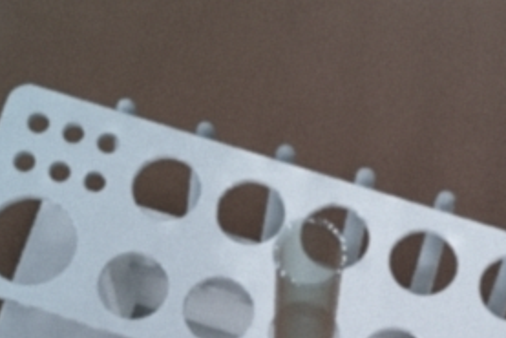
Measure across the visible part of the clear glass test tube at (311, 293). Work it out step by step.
Physical span ≈ 1.9 cm
Edge pixels: (274, 293), (339, 293)
Apparent span = 339 - 274 = 65 px
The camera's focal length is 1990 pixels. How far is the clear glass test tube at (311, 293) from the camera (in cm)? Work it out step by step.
Depth = focal length · physical span / apparent span = 1990 · 1.9 / 65 = 58.2 cm
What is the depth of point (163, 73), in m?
0.74
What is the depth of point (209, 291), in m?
0.66
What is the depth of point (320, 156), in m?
0.74
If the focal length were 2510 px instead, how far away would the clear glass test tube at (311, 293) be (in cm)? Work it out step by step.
Depth = focal length · physical span / apparent span = 2510 · 1.9 / 65 = 73.4 cm
